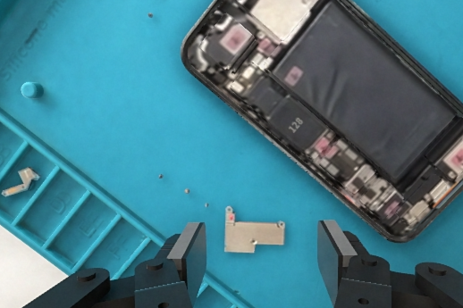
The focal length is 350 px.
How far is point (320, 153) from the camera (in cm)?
16.8
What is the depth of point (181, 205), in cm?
18.0
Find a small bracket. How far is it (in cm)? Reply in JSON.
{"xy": [29, 178], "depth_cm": 17.5}
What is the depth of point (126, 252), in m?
0.18
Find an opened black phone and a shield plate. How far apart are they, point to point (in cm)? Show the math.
Opened black phone: at (305, 53), depth ~ 16.0 cm
Shield plate: at (255, 235), depth ~ 18.0 cm
Difference in the image plane ~ 9.2 cm
Depth difference = 18.0 - 16.0 = 2.0 cm
Straight-line distance = sqrt(difference in the image plane**2 + depth difference**2) = sqrt(9.2**2 + 2.0**2) = 9.4 cm
